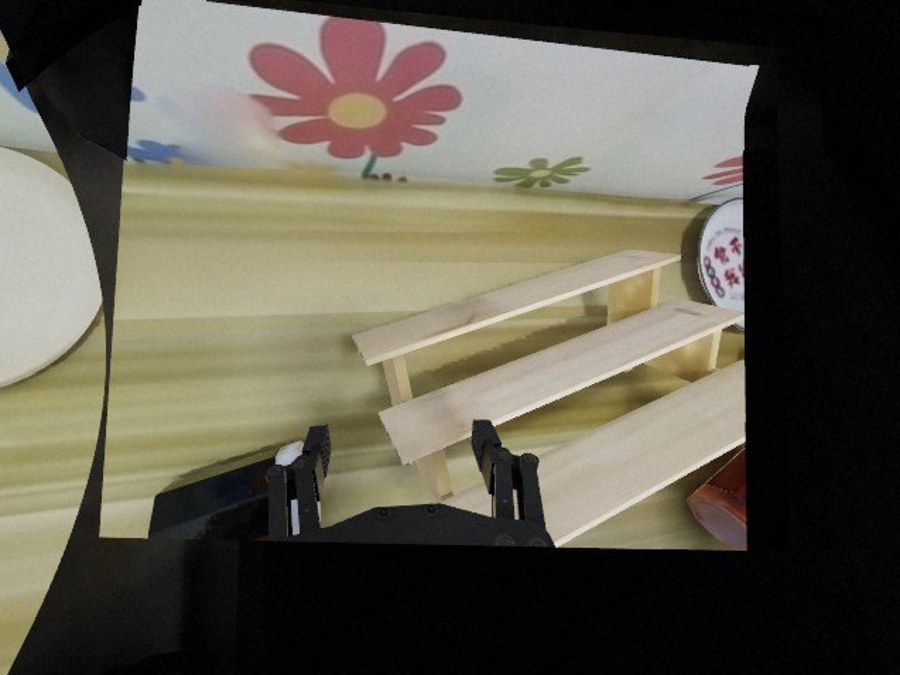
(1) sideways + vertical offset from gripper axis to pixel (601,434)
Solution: 147 millimetres right; 52 millimetres down.
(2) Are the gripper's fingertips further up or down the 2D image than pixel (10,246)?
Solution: Down.
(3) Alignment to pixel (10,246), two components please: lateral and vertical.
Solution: 332 millimetres left; 65 millimetres up.
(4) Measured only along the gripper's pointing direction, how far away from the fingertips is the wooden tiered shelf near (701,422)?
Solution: 43 millimetres.
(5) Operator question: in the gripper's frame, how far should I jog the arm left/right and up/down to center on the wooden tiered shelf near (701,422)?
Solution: 212 millimetres right; 39 millimetres down.
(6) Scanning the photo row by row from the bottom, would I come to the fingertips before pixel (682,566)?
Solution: No.
